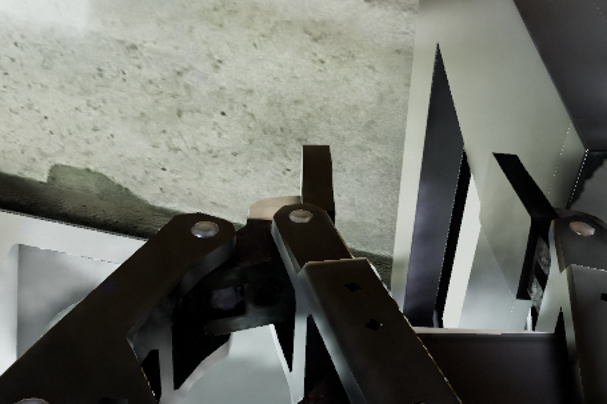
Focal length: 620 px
Say whether the point at (122, 126) is left of the gripper. Write 1 for yes and 0 for no.
1
Say whether the point at (430, 208) is left of the gripper. Write 1 for yes and 0 for no.
0
What is the up/down distance the TCP must travel in the tool frame to align with the point at (430, 208)? Use cm. A rough figure will do.
Down: 12 cm.
